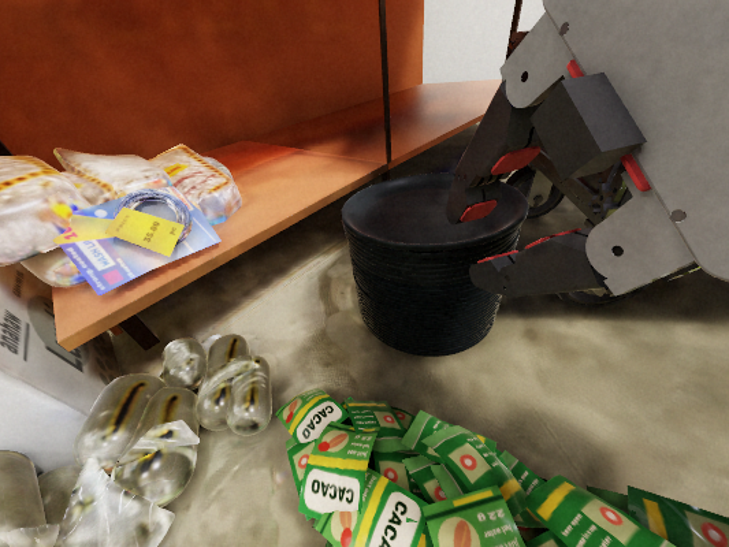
What's the distance from my viewpoint to the spot at pixel (724, 129)? Answer in a sentence.
In camera coordinates, the spot at pixel (724, 129) has a depth of 104 mm.
Give the depth of the washing line coil near (112, 235) relative to the camera. Answer in a sentence.
The washing line coil near (112, 235) is at a depth of 351 mm.
distance camera the bag containing beans near (33, 212)
Answer in a sentence.
The camera's distance to the bag containing beans near (33, 212) comes out to 304 mm.
Tell me the distance from the viewpoint to the spot at pixel (538, 54). Answer in a sentence.
The estimated depth of the spot at pixel (538, 54) from the camera is 166 mm.
Checking: how far is the washing line coil near (112, 235) from the spot at pixel (149, 126)? Answer in a sentence.
distance from the washing line coil near (112, 235) to the spot at pixel (149, 126) is roughly 734 mm
